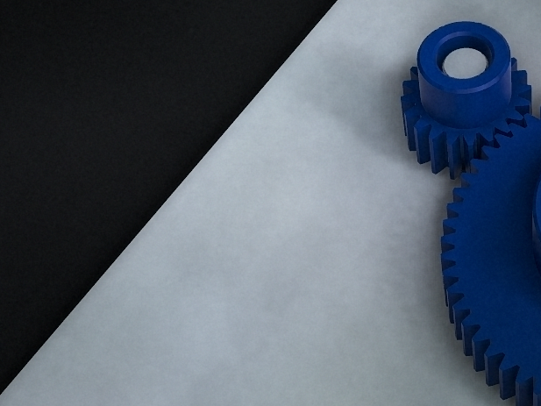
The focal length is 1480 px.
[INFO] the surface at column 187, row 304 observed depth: 9.9 inches
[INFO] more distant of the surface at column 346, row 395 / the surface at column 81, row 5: the surface at column 81, row 5
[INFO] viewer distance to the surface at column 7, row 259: 10.6 inches
